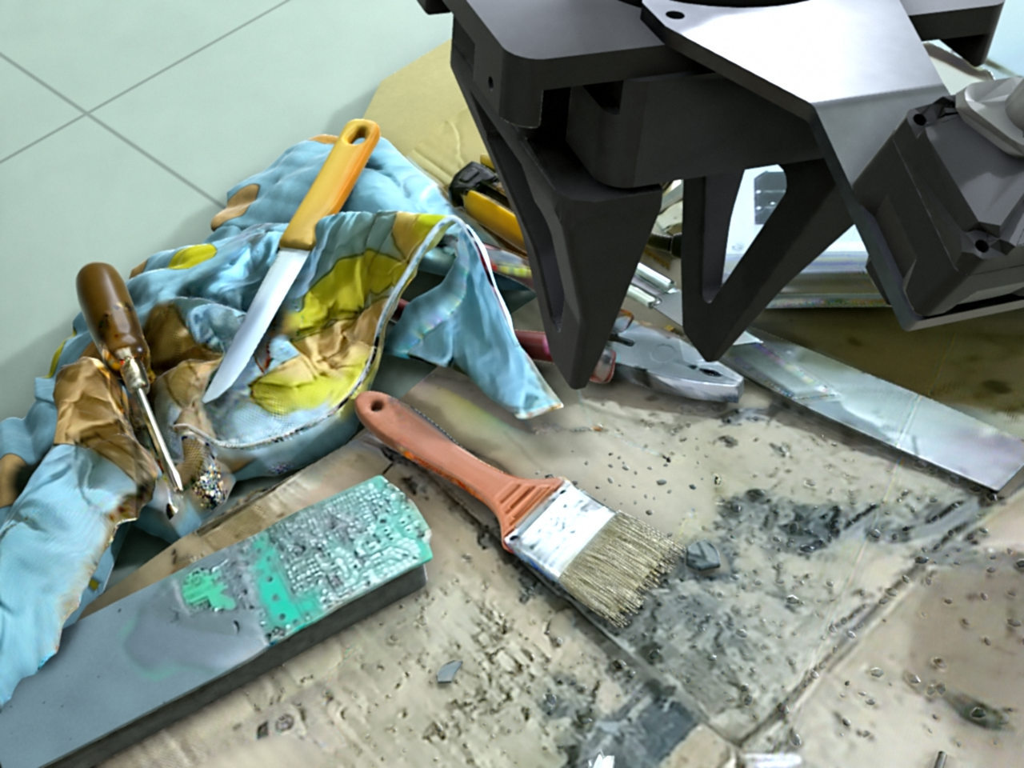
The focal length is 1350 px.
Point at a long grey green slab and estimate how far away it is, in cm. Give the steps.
Location: (311, 573)
Edges: (176, 572), (237, 688)
Size in pixels = √((237 − 176)² + (688 − 572)²) = 131 px
Actual size ≈ 5.2 cm
Depth = focal length × actual size ÷ size in pixels = 1350 × 5.2 ÷ 131 = 53.6 cm
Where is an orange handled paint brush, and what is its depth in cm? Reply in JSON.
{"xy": [598, 557], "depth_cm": 52.7}
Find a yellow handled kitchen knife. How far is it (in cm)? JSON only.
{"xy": [300, 231], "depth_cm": 62.7}
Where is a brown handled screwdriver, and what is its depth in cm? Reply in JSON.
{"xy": [126, 343], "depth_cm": 57.7}
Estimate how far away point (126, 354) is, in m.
0.575
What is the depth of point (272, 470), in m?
0.579
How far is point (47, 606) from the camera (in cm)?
49.6
